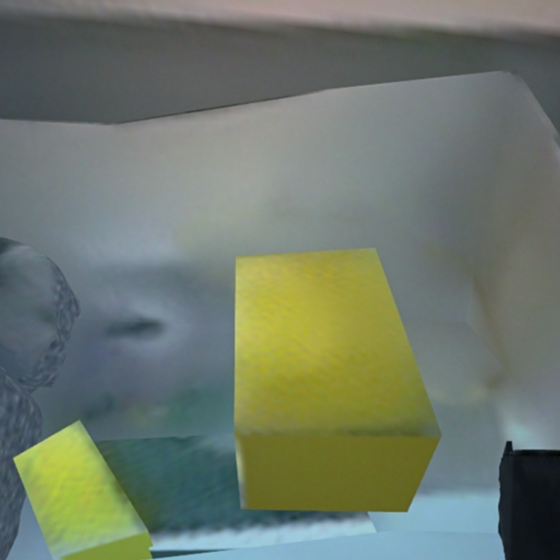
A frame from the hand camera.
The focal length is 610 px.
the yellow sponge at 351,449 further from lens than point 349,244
No
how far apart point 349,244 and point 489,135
Approximately 6.7 centimetres
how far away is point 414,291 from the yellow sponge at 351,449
Approximately 10.2 centimetres
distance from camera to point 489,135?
Approximately 22.4 centimetres
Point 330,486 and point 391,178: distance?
Approximately 11.5 centimetres
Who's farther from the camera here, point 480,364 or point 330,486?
Point 480,364
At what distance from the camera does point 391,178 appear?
Approximately 23.4 centimetres
